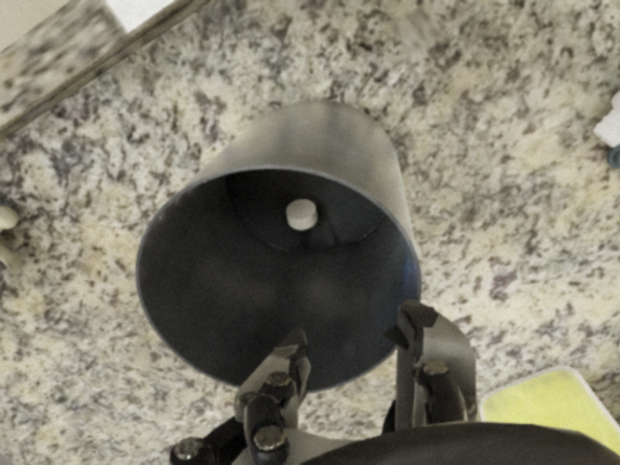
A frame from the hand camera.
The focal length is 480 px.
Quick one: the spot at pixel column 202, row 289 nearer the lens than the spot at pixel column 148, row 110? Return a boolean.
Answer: true
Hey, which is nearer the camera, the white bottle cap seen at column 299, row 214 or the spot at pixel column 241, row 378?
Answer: the spot at pixel column 241, row 378
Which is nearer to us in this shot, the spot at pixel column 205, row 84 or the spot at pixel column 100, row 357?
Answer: the spot at pixel column 205, row 84
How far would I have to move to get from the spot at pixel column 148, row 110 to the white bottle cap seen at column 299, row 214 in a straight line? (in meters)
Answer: 0.135 m
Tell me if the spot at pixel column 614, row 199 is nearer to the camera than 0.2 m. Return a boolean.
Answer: false
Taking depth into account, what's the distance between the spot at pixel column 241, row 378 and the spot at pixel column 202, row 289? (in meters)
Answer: 0.063 m
